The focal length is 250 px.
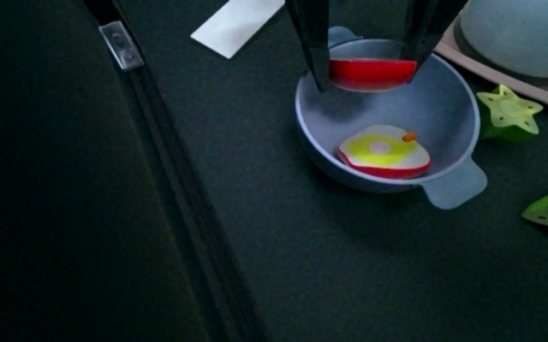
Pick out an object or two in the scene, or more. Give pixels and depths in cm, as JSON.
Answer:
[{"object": "white toy cleaver", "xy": [232, 34], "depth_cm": 26.6}, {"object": "light green star", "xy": [503, 115], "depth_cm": 18.8}]

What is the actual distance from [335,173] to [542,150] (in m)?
0.193

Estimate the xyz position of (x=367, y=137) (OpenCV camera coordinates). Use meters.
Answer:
(0.074, -0.027, 0.196)

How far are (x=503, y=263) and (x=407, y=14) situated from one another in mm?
186

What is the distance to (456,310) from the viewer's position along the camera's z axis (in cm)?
16.4

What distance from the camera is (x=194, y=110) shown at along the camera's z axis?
0.235m

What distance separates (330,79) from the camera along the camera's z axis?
17.0 centimetres

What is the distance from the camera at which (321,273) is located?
17.6cm

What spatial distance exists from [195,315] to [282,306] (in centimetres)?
6.3

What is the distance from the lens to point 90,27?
19.9 centimetres

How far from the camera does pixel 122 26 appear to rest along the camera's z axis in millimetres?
218

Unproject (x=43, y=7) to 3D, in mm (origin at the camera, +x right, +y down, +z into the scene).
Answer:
(-121, -86, 129)

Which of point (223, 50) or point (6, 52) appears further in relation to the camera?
point (223, 50)

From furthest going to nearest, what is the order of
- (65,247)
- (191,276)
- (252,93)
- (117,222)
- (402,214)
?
(252,93) > (402,214) > (191,276) > (117,222) > (65,247)

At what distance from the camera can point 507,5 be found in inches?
8.21

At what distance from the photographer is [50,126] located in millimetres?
86

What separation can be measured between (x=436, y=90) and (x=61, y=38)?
246 mm
